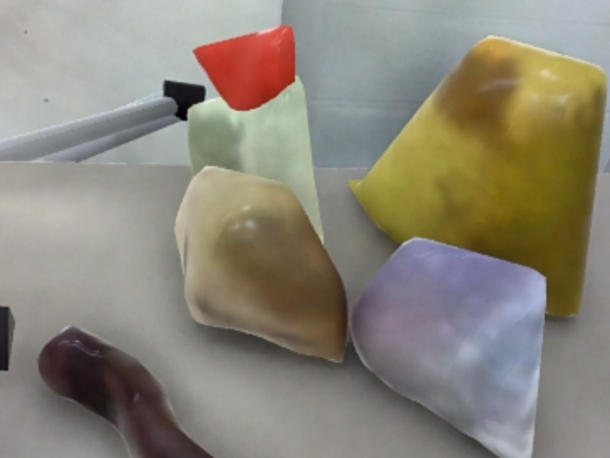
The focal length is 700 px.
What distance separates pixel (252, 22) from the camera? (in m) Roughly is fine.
Measured from the camera, pixel (252, 22) is 1.18 metres away.
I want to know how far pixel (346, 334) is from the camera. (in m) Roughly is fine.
In camera coordinates, pixel (346, 334) has a depth of 0.19 metres.
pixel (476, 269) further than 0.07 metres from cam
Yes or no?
yes
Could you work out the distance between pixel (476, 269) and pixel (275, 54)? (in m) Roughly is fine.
The vector from pixel (476, 269) to pixel (275, 54) has a length of 0.08 metres.
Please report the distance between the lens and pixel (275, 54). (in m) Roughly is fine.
The camera's distance to pixel (275, 54) comes out to 0.19 metres.
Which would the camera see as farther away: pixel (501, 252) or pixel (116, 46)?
Between pixel (501, 252) and pixel (116, 46), the one lying at greater depth is pixel (116, 46).
